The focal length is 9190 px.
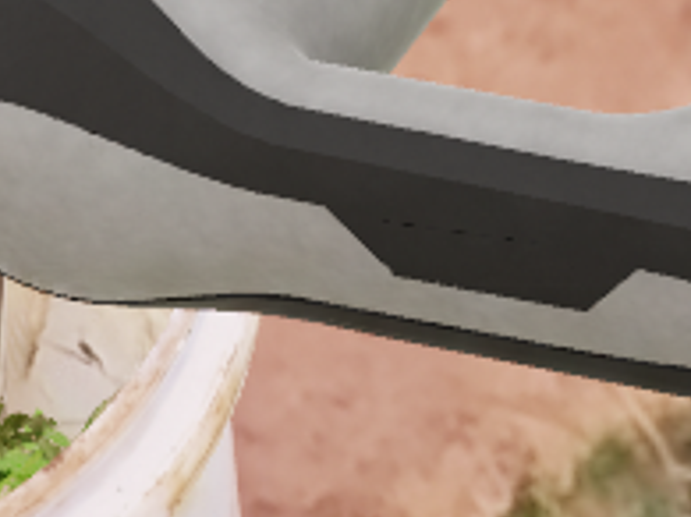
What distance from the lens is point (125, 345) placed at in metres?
2.494

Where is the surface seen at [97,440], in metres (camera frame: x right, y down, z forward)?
(-0.061, 0.045, 2.266)

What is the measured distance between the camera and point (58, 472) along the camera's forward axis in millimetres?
2260

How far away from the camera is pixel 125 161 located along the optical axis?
1944 mm

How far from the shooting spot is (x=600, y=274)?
1.907m

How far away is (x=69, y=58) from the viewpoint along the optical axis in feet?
6.365

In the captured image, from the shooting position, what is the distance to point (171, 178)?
194.3cm

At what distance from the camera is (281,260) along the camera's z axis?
6.393 feet

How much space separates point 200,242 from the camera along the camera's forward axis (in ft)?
6.406

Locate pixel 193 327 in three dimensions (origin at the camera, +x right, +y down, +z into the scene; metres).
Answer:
(-0.038, 0.017, 2.292)

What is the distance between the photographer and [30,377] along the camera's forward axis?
253.5 centimetres

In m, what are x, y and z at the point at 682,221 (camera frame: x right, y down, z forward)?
(0.069, -0.008, 1.890)
